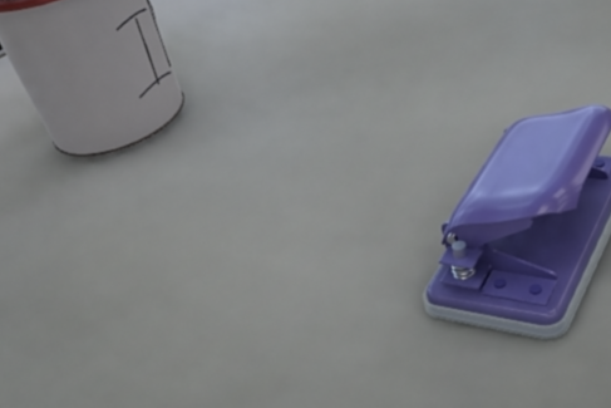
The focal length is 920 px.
How broad is the purple hole punch?
A. 5.5 centimeters B. 10.8 centimeters
-> A
The cup — depth?
A. 49.9 centimeters B. 31.9 centimeters C. 20.4 centimeters D. 78.1 centimeters
-> A
how long the purple hole punch is?
A. 12.8 centimeters B. 9.0 centimeters
-> B
